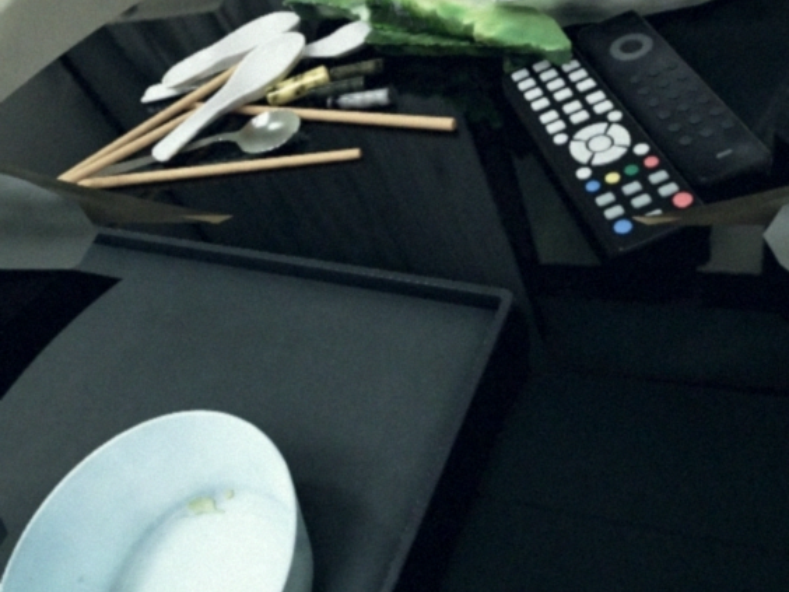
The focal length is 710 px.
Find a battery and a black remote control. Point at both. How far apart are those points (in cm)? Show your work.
Battery: at (374, 101), depth ≈ 47.0 cm
Black remote control: at (582, 105), depth ≈ 39.1 cm
Offset in the image plane ≈ 12.5 cm
Depth offset = 47.0 - 39.1 = 7.9 cm
Total distance = √(offset in the image plane² + depth offset²) = √(12.5² + 7.9²) = 14.8 cm
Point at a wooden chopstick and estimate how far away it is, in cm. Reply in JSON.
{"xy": [325, 115], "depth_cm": 47.6}
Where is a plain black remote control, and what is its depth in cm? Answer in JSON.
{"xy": [669, 123], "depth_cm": 37.0}
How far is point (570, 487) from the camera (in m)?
0.282
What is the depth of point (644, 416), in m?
0.291
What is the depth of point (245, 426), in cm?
27.5
